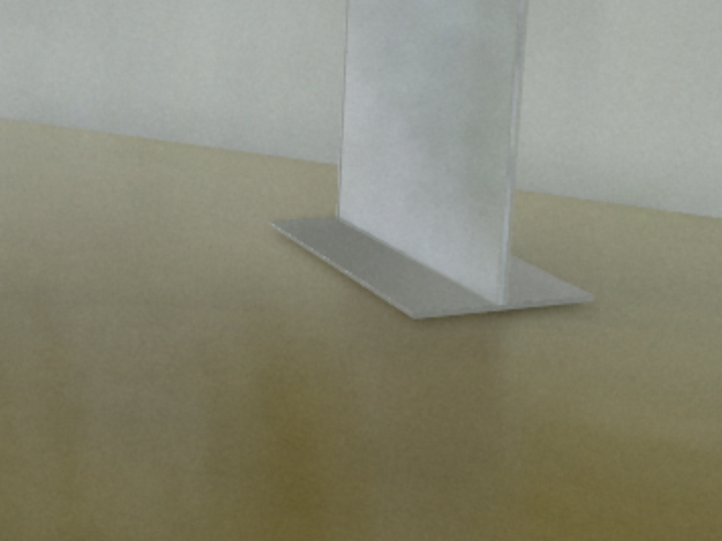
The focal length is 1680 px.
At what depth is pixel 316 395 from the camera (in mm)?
641

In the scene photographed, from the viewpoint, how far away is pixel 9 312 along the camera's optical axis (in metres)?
0.753

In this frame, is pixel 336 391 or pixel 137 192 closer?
pixel 336 391

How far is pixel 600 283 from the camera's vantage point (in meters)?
0.813

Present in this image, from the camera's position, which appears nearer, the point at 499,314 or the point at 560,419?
the point at 560,419

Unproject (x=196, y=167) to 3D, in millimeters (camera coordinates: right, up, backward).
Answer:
(-108, 67, -1101)

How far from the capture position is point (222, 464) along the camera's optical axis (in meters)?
0.567

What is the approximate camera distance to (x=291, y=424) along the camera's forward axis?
1.997 ft

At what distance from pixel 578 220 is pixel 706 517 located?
438mm

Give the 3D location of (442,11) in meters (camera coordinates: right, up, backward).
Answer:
(0.039, 0.124, -0.806)

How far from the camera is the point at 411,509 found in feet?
1.740

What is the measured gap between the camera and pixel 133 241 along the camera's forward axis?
89.3cm

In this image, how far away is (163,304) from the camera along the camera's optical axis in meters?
0.769

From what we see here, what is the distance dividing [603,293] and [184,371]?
22.5 centimetres

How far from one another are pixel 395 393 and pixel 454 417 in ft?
0.116

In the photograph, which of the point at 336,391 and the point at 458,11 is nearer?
the point at 336,391

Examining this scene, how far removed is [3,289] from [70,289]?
3.2 centimetres
